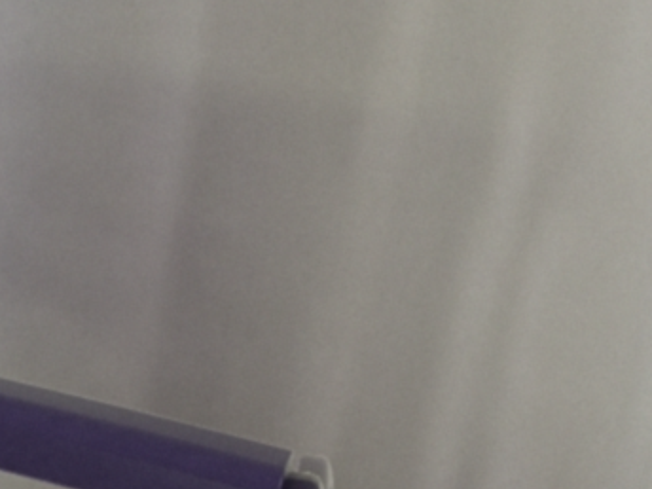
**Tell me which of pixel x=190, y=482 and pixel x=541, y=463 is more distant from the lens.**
pixel x=541, y=463

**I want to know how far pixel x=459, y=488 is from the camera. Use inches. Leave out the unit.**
5.8

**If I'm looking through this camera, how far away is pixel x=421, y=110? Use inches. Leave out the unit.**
5.5

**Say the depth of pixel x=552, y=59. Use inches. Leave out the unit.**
5.5

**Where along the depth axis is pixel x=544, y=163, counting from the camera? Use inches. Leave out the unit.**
5.5

